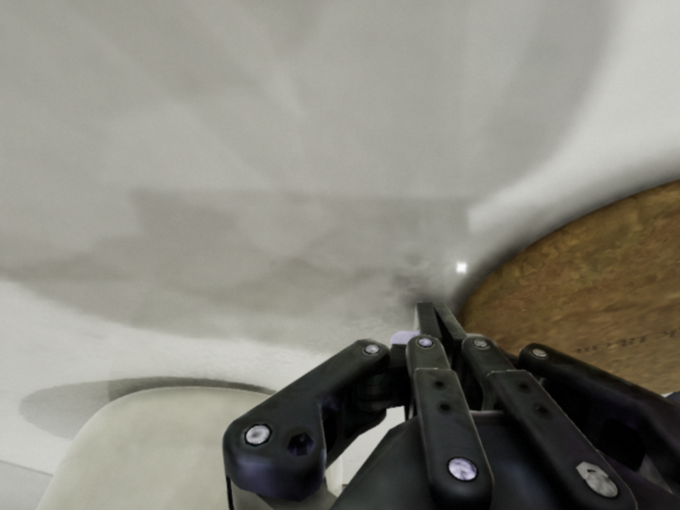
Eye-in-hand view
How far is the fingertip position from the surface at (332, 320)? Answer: 48mm.
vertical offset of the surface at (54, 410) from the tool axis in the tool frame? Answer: Down 110mm.
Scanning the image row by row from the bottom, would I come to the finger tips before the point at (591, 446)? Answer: No.
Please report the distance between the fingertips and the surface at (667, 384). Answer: 173mm.
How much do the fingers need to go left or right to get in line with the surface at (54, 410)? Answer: Left 269mm.
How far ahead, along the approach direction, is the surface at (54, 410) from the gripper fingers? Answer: 74mm.
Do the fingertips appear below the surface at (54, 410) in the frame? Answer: No.
